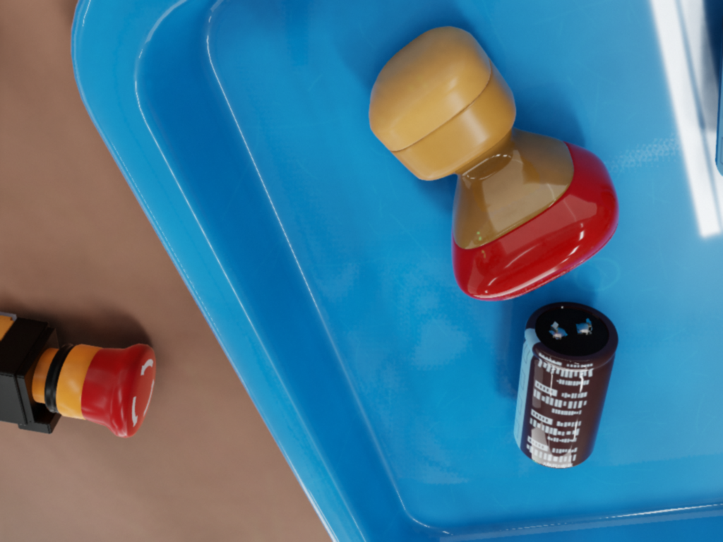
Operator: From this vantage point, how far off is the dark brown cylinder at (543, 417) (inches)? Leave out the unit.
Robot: 10.6
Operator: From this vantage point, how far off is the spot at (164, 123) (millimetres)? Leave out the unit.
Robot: 204
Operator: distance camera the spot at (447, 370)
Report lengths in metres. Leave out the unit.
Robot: 0.302
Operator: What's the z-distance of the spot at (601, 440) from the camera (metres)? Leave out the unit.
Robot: 0.324
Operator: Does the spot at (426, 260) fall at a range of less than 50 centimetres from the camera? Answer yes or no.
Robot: Yes
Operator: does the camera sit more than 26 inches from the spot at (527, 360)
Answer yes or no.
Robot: No
